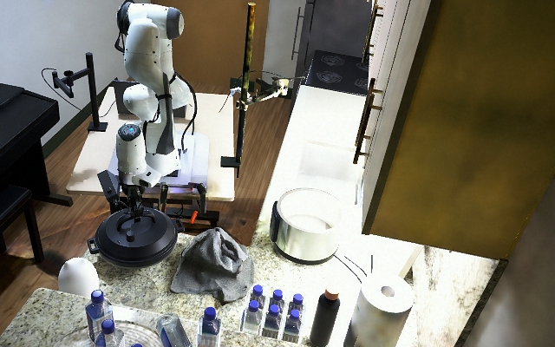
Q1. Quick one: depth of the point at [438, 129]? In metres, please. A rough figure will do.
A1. 1.0 m

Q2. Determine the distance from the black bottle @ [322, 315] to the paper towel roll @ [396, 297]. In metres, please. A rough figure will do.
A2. 0.2 m

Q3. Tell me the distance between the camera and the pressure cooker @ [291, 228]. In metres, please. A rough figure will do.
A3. 1.8 m

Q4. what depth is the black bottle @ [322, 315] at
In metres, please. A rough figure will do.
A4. 1.5 m

